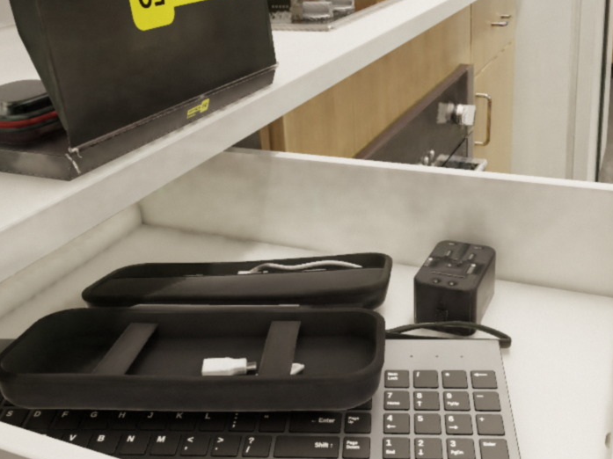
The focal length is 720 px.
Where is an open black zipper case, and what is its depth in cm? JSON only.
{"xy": [338, 328], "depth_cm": 49.5}
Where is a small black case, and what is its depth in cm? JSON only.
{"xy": [32, 106], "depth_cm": 50.1}
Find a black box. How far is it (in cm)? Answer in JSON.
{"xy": [199, 39], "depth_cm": 53.8}
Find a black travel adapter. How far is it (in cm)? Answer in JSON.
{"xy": [460, 287], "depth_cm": 52.8}
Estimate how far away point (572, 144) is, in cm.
188.6
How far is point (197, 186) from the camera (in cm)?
71.1
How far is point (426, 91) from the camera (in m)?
1.135
